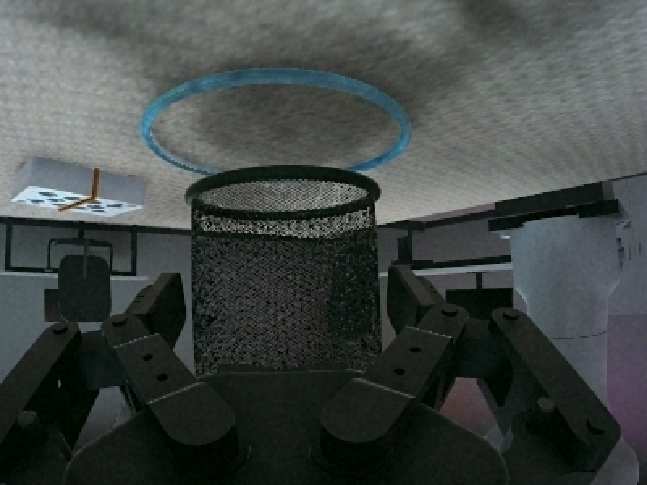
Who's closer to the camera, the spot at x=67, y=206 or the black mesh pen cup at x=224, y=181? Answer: black mesh pen cup at x=224, y=181
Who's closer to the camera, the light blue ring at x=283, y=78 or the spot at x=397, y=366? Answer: spot at x=397, y=366
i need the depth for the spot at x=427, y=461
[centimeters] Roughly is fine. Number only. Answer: 6
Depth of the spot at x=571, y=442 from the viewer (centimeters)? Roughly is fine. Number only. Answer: 6
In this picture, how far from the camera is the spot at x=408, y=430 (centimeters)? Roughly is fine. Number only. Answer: 7
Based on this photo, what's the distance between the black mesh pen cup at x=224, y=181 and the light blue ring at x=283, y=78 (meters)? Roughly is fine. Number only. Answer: 0.04
